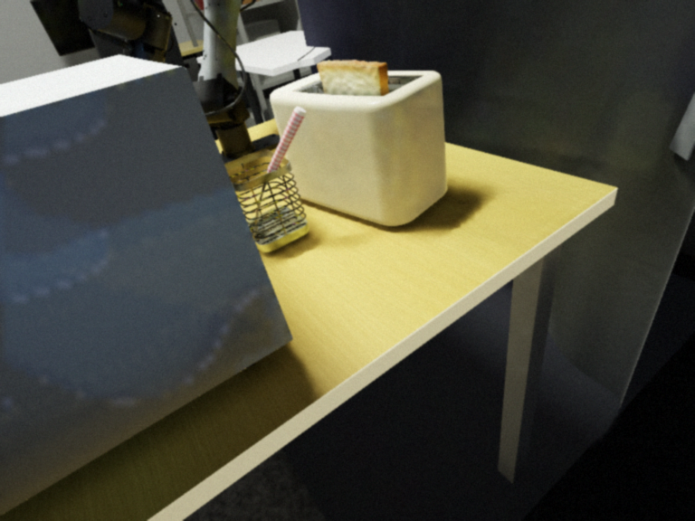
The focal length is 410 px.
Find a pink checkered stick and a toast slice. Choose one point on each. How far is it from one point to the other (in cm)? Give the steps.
Pink checkered stick: pixel (295, 116), depth ~ 44.9 cm
Toast slice: pixel (363, 80), depth ~ 46.0 cm
Offset in the image plane ~ 8.8 cm
Depth offset = 46.0 - 44.9 = 1.1 cm
Straight-line distance = sqrt(offset in the image plane**2 + depth offset**2) = sqrt(8.8**2 + 1.1**2) = 8.9 cm
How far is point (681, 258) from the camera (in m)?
1.34
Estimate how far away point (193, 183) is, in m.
0.27
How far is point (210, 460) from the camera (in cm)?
31.6
